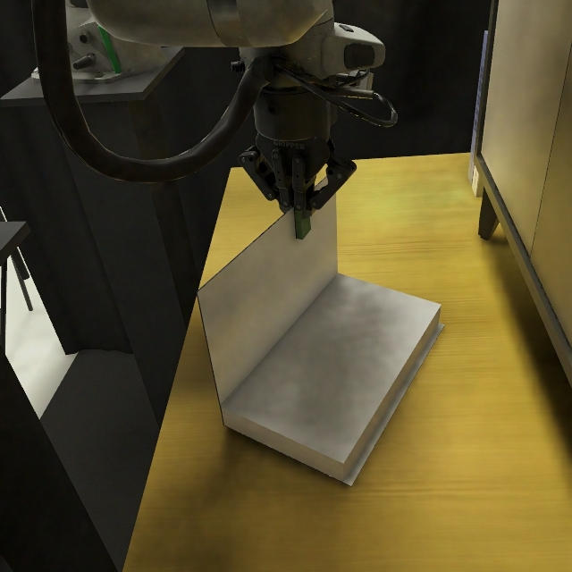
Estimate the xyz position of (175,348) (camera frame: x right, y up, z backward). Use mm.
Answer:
(-240, -135, -1277)

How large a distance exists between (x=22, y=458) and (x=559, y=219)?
0.619 metres

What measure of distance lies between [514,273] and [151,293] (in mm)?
698

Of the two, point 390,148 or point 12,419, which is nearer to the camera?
point 12,419

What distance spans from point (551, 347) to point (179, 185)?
1.019 metres

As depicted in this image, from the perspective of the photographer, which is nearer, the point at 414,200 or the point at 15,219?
the point at 414,200

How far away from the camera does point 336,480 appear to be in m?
0.582

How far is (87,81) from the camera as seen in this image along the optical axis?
93.5cm

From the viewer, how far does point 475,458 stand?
1.929 ft

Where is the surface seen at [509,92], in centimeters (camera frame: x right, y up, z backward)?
(25.5, 22.0, -67.0)

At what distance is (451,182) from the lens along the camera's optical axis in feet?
3.416

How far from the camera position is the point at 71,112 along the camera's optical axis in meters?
0.447

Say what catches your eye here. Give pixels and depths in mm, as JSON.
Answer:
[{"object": "open book", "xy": [305, 332], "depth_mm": 704}]

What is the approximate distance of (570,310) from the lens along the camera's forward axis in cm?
51.0

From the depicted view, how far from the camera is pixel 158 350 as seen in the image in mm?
1288

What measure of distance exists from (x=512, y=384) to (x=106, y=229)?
2.532 feet

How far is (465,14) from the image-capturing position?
45.02 inches

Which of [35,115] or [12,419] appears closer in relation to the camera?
[12,419]
